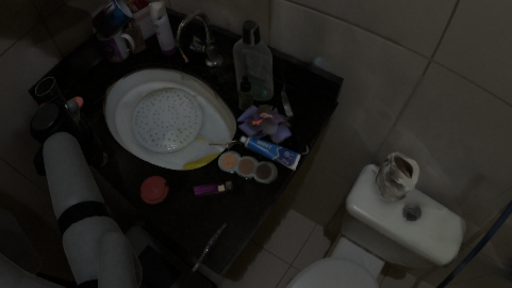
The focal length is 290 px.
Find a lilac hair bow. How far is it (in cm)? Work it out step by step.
Position in the image: (259, 117)
Edge pixels: (240, 115), (289, 129)
Span in the image = √((289 − 240)² + (129 − 115)²) = 51 px
Physical span ≈ 11.3 cm
Distance from the camera = focal length × physical span ÷ span in the image = 290 × 11.3 ÷ 51 = 64.3 cm
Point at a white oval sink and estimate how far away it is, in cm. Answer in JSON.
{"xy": [174, 76], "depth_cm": 82.5}
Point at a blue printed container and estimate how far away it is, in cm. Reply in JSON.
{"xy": [116, 18], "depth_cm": 70.4}
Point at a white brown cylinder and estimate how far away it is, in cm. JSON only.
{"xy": [387, 182], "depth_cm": 61.0}
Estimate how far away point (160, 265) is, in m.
1.097
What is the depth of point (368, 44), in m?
0.519
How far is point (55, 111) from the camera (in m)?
0.330
